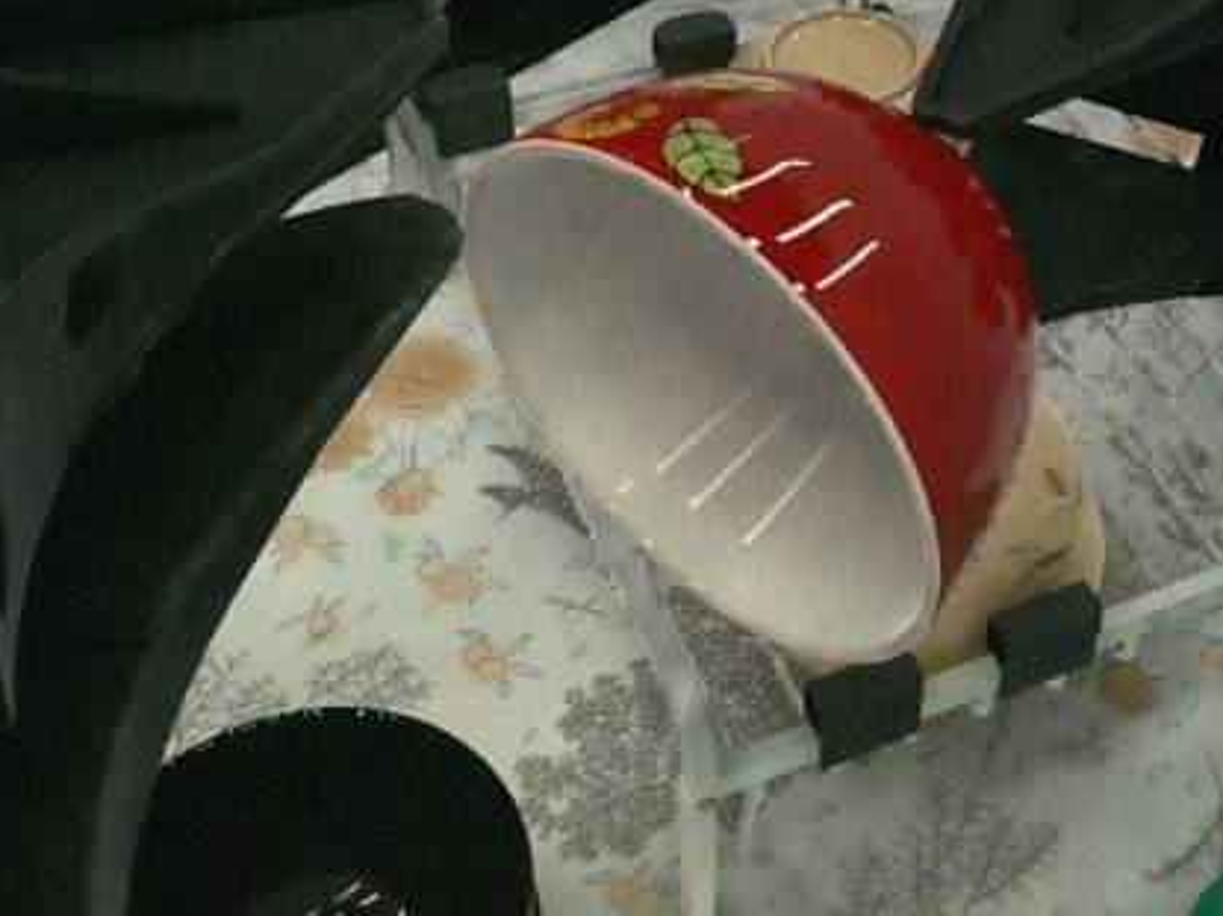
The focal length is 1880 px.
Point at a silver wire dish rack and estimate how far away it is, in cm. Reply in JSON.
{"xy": [894, 693], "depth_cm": 49.4}
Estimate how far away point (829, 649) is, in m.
0.355
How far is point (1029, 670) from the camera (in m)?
0.522
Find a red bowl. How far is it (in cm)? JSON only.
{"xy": [829, 434], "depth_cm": 39.5}
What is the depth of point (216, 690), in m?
0.588
